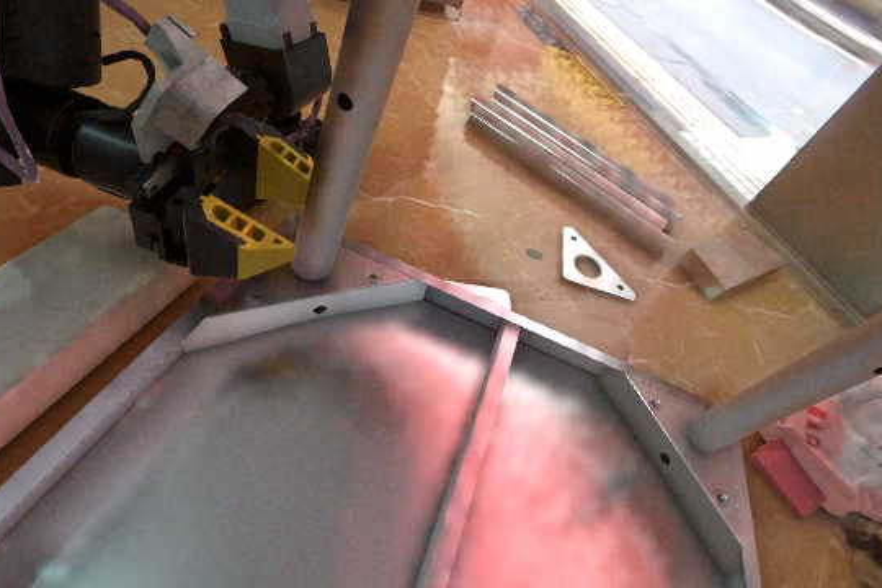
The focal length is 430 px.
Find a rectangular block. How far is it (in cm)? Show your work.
Location: (735, 263)
Opposite edges: (723, 237), (744, 287)
Span in pixels = sqrt((744 - 723)**2 + (287 - 237)**2) = 54 px
Physical span ~ 8.7 cm
Distance = focal length * physical span / span in pixels = 430 * 8.7 / 54 = 69.3 cm
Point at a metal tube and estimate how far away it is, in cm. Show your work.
Location: (626, 222)
Opposite edges: (471, 114), (666, 247)
Span in pixels = sqrt((666 - 471)**2 + (247 - 114)**2) = 236 px
Physical span ~ 37.0 cm
Distance = focal length * physical span / span in pixels = 430 * 37.0 / 236 = 67.4 cm
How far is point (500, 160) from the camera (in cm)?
68.5
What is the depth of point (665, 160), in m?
0.88
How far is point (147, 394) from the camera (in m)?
0.32
